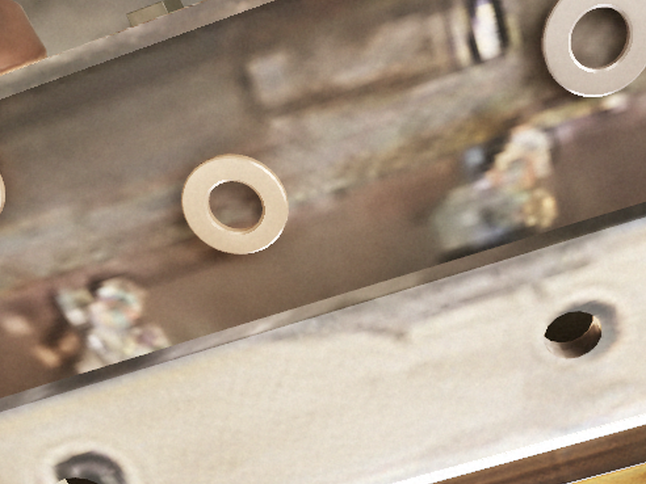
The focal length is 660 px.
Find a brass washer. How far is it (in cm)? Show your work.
Position in the image: (212, 175)
Edges: (197, 166), (272, 241)
Size in the image = √((272 − 197)² + (241 − 166)²) = 106 px
Real size ≈ 2.3 cm
Depth = focal length × real size ÷ size in the image = 660 × 2.3 ÷ 106 = 14.3 cm
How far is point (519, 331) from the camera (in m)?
0.109
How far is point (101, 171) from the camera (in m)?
0.144
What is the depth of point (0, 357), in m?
0.164
